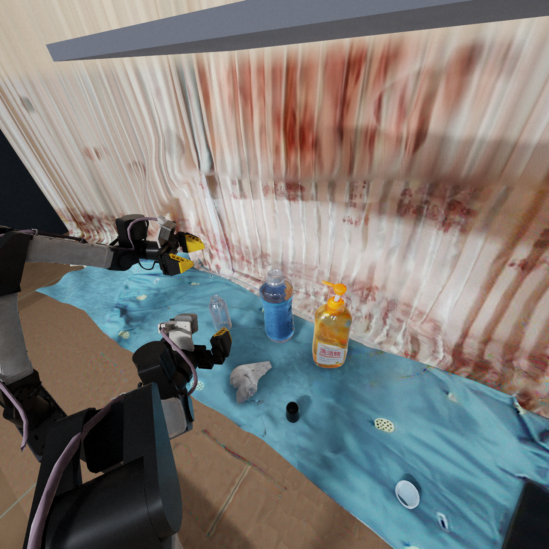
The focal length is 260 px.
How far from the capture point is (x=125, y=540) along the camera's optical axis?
189 mm

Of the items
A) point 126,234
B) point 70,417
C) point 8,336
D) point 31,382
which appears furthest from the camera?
point 126,234

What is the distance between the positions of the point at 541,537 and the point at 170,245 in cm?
95.6

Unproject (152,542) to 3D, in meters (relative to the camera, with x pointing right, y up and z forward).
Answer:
(-0.091, -0.199, 0.196)

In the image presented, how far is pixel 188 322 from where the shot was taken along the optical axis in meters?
0.545

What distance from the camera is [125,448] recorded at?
0.732 ft

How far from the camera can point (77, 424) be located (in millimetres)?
240

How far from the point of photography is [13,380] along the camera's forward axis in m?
0.544

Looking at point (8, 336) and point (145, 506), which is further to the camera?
point (8, 336)

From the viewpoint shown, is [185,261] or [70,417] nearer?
[70,417]

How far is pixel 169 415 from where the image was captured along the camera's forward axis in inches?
14.54

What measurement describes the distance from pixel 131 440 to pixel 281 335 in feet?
1.733

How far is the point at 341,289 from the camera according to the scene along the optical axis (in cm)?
52.9

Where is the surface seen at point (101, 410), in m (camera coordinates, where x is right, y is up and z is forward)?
(-0.174, -0.137, 0.264)

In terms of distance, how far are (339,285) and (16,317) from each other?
65.6 centimetres

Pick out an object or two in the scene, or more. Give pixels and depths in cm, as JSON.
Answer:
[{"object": "yellow dish soap bottle", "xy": [331, 341], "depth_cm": 60.8}, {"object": "white round bottle cap", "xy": [408, 496], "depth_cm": 48.7}, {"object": "large blue-labeled plastic bottle", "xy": [282, 318], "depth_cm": 69.2}, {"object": "small clear plastic bottle", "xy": [216, 312], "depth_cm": 74.9}]

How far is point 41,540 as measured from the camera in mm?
184
